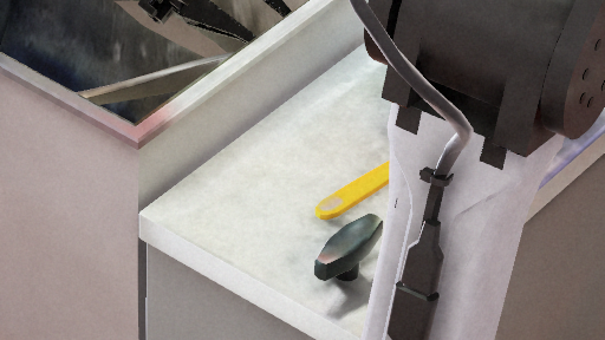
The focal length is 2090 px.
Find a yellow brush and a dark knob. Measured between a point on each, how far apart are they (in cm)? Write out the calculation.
Yellow brush: at (373, 182), depth ≈ 135.8 cm
Dark knob: at (370, 228), depth ≈ 128.6 cm
Difference in the image plane ≈ 2.8 cm
Depth difference = 135.8 − 128.6 = 7.2 cm
Straight-line distance = √(difference in the image plane² + depth difference²) = √(2.8² + 7.2²) = 7.7 cm
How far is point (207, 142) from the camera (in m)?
1.38
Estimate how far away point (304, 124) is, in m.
1.41
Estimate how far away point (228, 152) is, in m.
1.38
